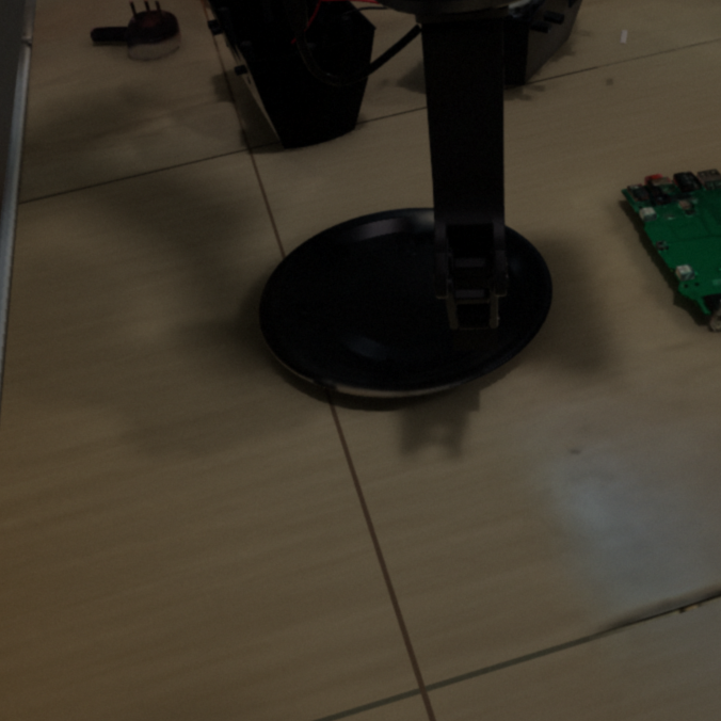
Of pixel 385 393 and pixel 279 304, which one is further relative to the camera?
pixel 279 304

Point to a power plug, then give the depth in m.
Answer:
(153, 30), 0.711 m

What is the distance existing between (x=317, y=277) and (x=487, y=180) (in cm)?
20.1

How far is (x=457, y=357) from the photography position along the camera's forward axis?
404 mm

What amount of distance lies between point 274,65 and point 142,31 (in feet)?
0.873

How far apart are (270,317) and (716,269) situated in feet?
0.750

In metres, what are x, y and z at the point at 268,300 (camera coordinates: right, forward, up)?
(-0.049, 0.437, 0.032)

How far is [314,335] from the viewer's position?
1.404ft

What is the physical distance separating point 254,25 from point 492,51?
43.1 cm

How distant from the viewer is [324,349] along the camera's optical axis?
1.376 ft

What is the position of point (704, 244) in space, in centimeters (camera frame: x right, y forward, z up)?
(18.1, 43.3, 6.1)

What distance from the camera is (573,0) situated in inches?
22.65

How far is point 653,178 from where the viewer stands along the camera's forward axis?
1.560 feet

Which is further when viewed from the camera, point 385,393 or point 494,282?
point 385,393

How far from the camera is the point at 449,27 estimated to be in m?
0.237

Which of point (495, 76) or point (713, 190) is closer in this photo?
point (495, 76)

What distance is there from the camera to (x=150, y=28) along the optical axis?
715mm

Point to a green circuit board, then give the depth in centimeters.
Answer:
(708, 233), 43.9 centimeters

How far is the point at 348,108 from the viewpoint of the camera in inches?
21.95
